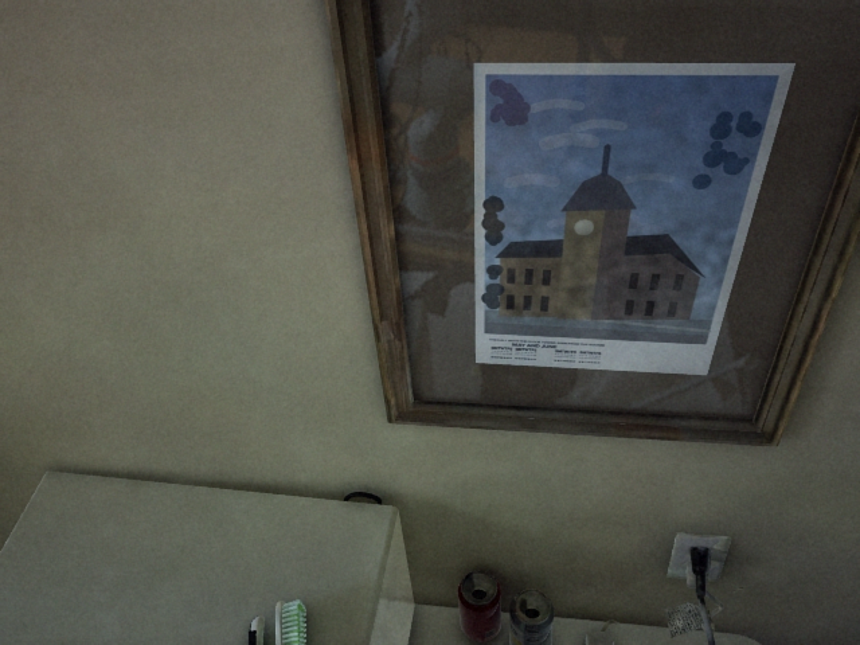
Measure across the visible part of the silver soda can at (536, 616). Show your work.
Actual span ≈ 6.3 cm
Edges: (509, 616), (553, 616)
Apparent span = 553 − 509 = 44 px
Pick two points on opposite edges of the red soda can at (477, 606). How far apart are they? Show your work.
Actual span ≈ 6.4 cm
Edges: (458, 606), (501, 606)
Apparent span = 501 − 458 = 43 px
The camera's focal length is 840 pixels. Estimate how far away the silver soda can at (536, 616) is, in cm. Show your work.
Depth = focal length × actual span / apparent span = 840 × 6.3 / 44 = 120.3 cm
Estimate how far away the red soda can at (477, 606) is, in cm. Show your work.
Depth = focal length × actual span / apparent span = 840 × 6.4 / 43 = 125.0 cm
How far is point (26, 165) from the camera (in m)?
0.833
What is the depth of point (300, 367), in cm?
100.1
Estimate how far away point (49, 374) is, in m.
1.073
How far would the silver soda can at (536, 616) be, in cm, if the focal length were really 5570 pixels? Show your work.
Depth = focal length × actual span / apparent span = 5570 × 6.3 / 44 = 797.5 cm
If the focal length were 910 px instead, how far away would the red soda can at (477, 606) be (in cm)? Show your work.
Depth = focal length × actual span / apparent span = 910 × 6.4 / 43 = 135.4 cm
